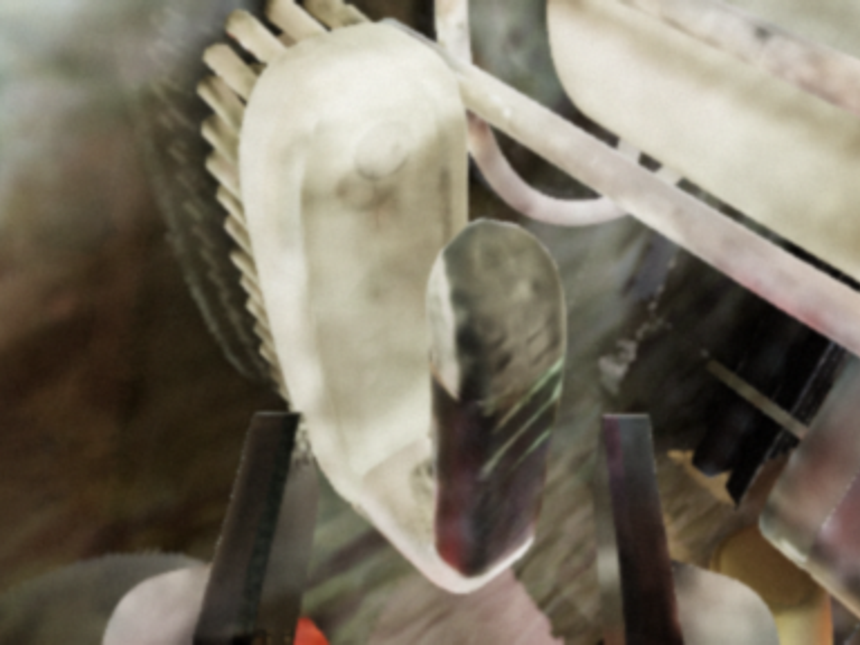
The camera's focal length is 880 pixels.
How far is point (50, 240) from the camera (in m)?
0.138
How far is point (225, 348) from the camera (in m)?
0.174
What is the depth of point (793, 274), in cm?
10.1
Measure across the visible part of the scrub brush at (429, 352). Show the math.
True size ≈ 9.6 cm
Edges: (246, 11), (531, 541)
Apparent size = √((531 - 246)² + (541 - 11)²) = 602 px
